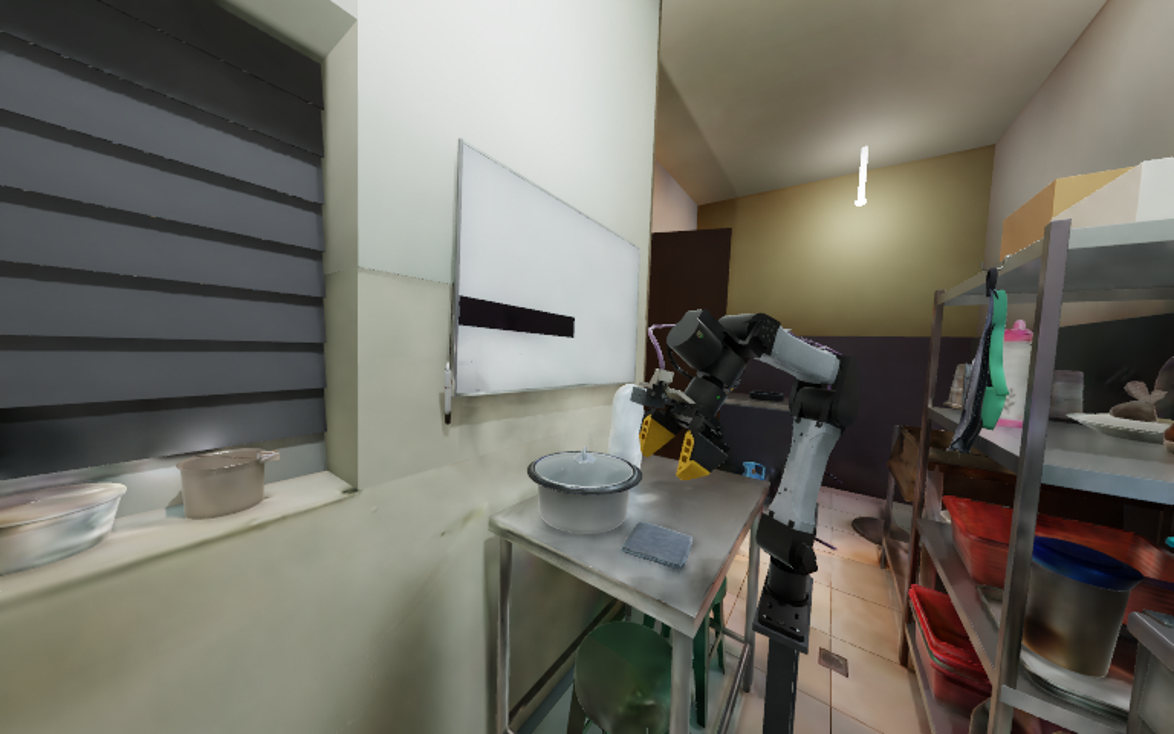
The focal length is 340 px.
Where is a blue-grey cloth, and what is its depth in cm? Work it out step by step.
Pixel: (642, 546)
Endpoints: (628, 535), (689, 554)
Apparent size = sqrt((689 - 628)**2 + (554 - 535)**2) = 64 px
Physical size ~ 14.1 cm
Depth = focal length * physical size / apparent size = 340 * 14.1 / 64 = 74.9 cm
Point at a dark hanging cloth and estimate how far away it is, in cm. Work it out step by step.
Pixel: (977, 415)
Endpoints: (971, 447), (1006, 295)
Apparent size = sqrt((1006 - 971)**2 + (447 - 295)**2) = 156 px
Physical size ~ 36.3 cm
Depth = focal length * physical size / apparent size = 340 * 36.3 / 156 = 79.1 cm
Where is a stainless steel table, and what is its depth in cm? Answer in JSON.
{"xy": [729, 497], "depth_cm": 108.7}
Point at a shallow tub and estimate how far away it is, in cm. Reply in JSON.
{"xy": [34, 525], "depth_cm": 42.4}
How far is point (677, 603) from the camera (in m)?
0.62
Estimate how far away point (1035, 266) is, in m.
0.87
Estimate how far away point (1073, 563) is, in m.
0.69
